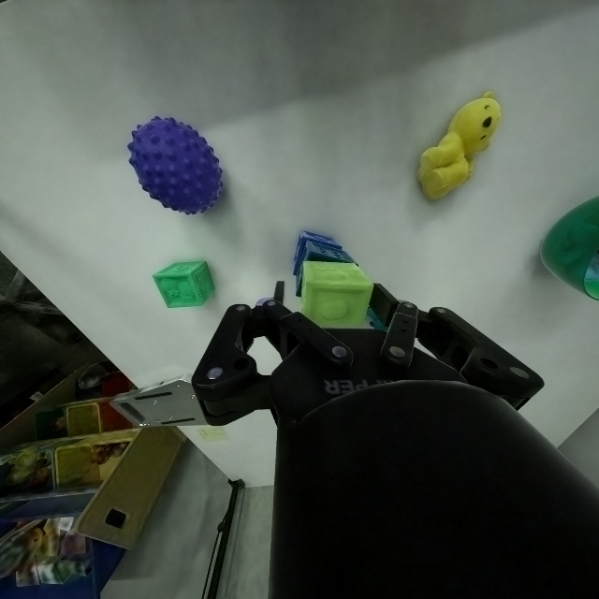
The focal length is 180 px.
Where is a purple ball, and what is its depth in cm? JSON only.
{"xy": [154, 153], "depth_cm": 16.1}
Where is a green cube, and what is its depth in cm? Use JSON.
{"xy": [181, 292], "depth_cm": 26.3}
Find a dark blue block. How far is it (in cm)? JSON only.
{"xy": [310, 250], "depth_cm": 18.6}
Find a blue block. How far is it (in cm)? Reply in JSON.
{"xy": [296, 265], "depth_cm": 24.4}
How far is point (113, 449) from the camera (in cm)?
77.2
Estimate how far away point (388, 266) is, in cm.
30.4
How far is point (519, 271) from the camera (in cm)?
31.2
